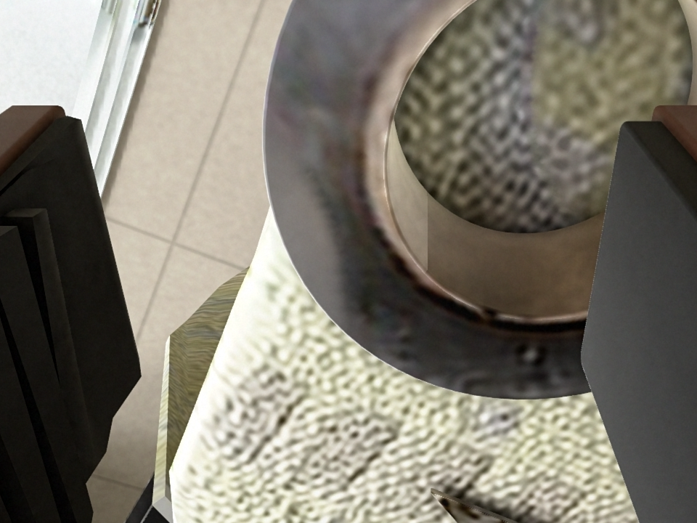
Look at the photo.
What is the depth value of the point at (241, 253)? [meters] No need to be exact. 1.07
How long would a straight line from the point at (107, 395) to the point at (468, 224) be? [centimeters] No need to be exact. 6
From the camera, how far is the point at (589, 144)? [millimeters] 105
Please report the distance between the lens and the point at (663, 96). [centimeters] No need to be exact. 10
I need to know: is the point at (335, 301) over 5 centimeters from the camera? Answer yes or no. yes
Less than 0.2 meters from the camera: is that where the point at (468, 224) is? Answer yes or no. yes
